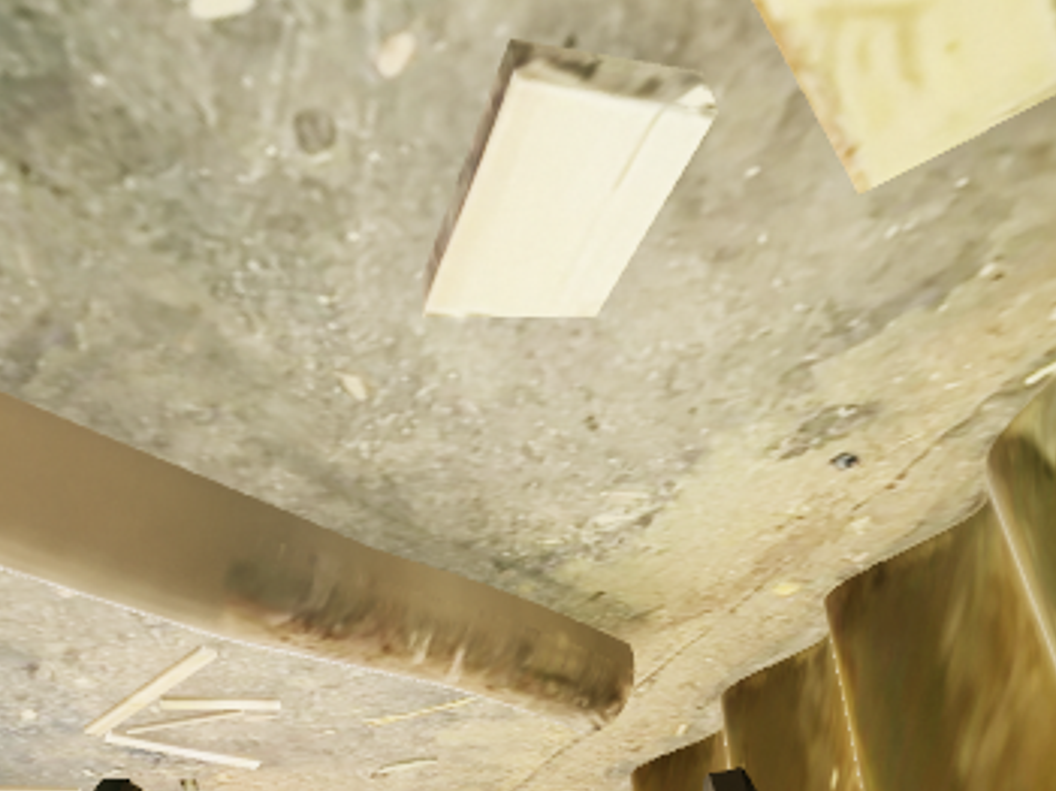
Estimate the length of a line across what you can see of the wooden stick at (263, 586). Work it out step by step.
Physical span ≈ 3.5 cm
Opposite edges: (246, 642), (288, 510)
Span in pixels = √((288 - 246)² + (642 - 510)²) = 139 px
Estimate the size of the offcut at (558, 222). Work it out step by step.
Physical span ≈ 4.9 cm
Opposite edges: (523, 316), (620, 57)
Span in pixels = √((620 - 523)² + (316 - 57)²) = 277 px
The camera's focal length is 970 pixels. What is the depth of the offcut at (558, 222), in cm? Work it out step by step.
Distance = focal length · physical span / span in pixels = 970 · 4.9 / 277 = 17.2 cm
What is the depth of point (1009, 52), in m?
0.147
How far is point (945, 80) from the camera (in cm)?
15.0
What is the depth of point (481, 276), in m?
0.179
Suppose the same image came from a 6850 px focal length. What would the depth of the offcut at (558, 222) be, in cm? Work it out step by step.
Distance = focal length · physical span / span in pixels = 6850 · 4.9 / 277 = 121.2 cm
